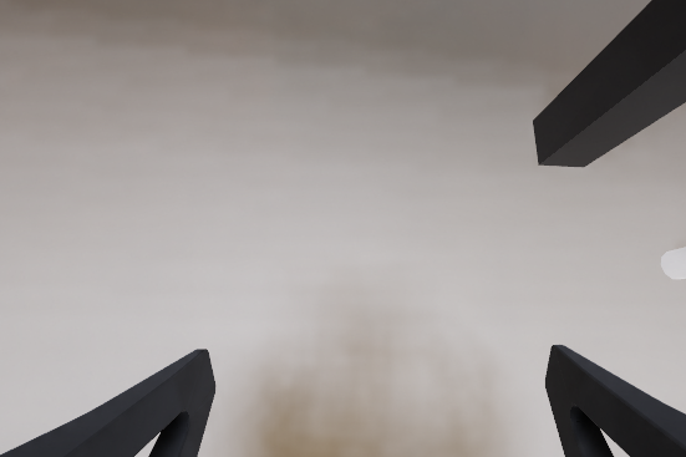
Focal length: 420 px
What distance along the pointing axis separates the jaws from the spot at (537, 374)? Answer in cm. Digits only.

10.5

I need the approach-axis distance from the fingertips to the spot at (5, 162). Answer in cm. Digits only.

14.5

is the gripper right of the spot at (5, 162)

yes

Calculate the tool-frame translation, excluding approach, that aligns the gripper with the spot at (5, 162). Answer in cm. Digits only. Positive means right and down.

(-21.4, -1.4)

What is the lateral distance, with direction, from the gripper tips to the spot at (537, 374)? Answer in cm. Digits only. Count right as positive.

9.3

